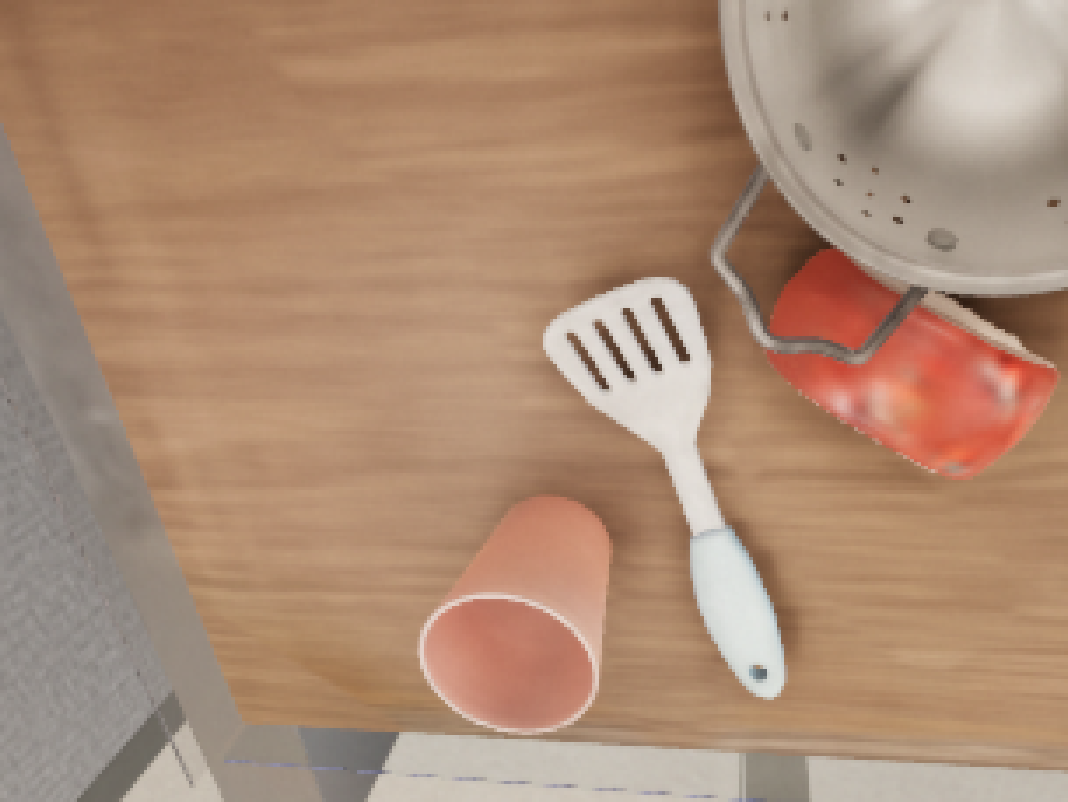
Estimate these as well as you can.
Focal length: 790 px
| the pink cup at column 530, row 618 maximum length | 6 cm. |
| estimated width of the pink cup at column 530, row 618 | 4 cm. |
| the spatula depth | 21 cm. |
